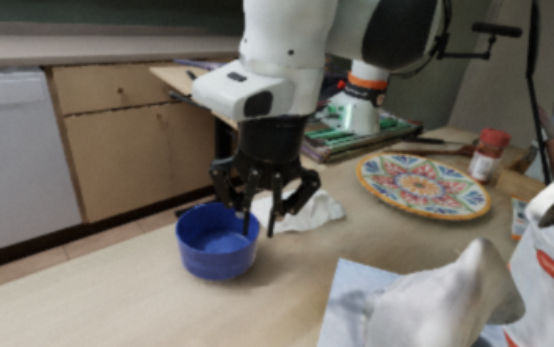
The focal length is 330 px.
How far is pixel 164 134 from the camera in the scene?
182.7 cm

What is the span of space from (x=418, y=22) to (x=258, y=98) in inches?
6.69

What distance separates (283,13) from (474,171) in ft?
2.042

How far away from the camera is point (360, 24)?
320mm

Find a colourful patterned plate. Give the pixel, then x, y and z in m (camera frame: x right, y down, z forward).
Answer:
(419, 176), at (0.320, 0.005, 0.704)

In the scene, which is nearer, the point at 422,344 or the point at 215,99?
the point at 422,344

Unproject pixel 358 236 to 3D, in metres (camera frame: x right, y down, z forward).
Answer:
(0.133, 0.098, 0.513)

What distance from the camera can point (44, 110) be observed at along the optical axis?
56.14 inches

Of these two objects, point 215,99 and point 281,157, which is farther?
point 281,157

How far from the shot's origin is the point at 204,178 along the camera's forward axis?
84.08 inches

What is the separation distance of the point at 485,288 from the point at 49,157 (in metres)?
1.762

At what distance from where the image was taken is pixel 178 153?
1.933 metres

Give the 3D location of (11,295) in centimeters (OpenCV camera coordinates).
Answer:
(-29.0, 13.4, 37.9)

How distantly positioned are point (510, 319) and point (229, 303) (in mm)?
294

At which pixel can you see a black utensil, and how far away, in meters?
(535, 21), 0.252 meters

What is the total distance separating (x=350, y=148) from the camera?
0.935 meters

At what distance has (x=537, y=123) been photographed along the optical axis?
0.280 metres

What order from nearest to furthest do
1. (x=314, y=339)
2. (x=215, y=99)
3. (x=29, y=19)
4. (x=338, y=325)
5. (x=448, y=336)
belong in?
(x=448, y=336) → (x=338, y=325) → (x=215, y=99) → (x=314, y=339) → (x=29, y=19)

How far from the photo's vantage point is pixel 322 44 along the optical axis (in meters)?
0.306

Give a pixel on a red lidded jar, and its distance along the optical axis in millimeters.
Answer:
(487,160), 672 millimeters
